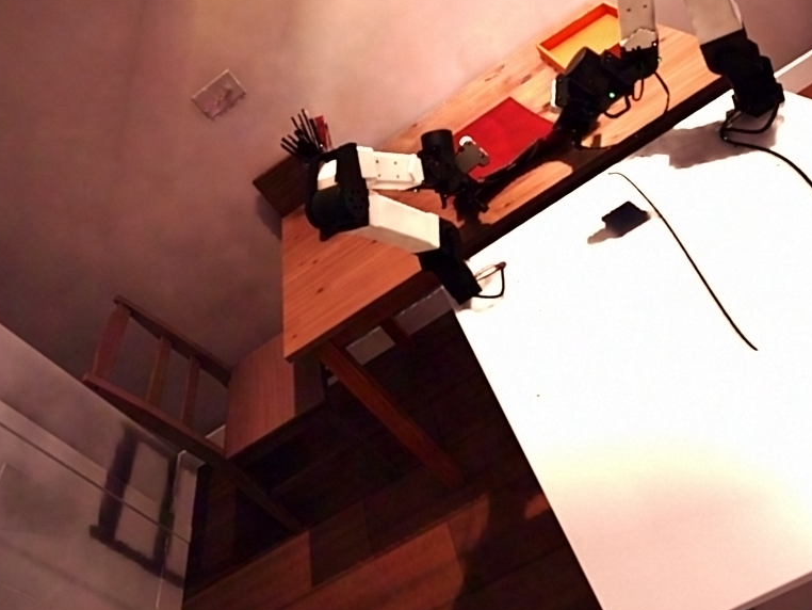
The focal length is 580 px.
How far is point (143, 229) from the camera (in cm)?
199.0
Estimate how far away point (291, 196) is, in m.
1.951
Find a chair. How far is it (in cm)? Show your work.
Position in the image: (256, 388)
Opposite edges: (115, 309), (333, 464)
Apparent size = √((333 - 115)² + (464 - 309)²) = 267 px
True size ≈ 84.6 cm
Depth = focal length · true size / apparent size = 580 · 84.6 / 267 = 183.8 cm
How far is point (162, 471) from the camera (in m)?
2.373
